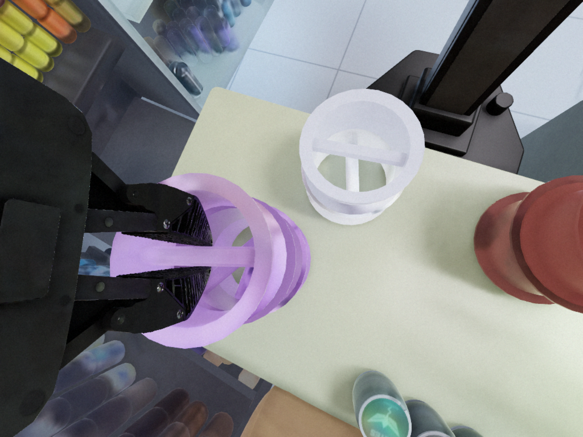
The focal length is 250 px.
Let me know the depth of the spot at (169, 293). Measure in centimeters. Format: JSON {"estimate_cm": 12.9}
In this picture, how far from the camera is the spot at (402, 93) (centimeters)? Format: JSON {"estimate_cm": 84.7}
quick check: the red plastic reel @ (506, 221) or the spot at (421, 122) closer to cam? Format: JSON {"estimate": "red plastic reel @ (506, 221)"}
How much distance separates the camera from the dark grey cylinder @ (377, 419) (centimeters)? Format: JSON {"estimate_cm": 27.4}
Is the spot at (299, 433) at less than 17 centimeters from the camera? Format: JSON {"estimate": false}
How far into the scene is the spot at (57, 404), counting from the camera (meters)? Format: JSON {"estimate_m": 0.416}
